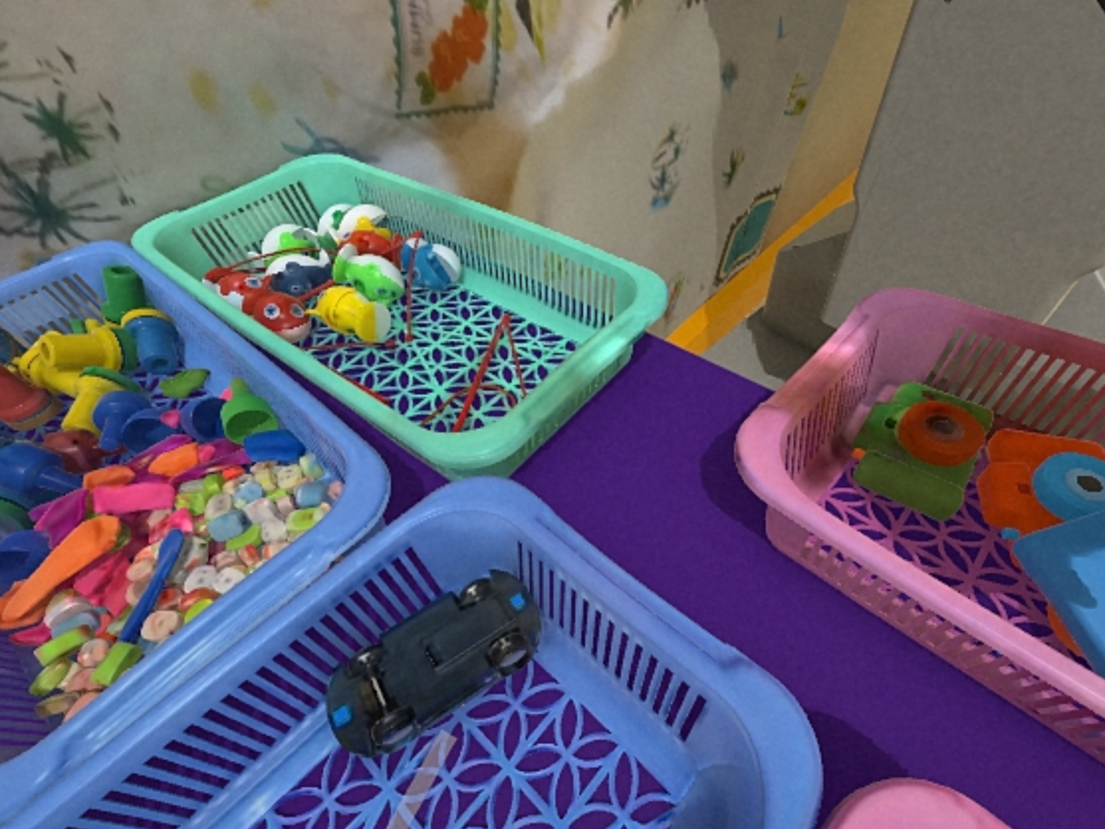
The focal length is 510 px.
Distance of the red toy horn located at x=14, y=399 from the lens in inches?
9.5 in
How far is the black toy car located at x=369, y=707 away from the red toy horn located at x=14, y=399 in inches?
9.8 in
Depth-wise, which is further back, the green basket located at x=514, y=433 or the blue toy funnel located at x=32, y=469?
the blue toy funnel
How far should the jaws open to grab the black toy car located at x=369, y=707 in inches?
1.3 in
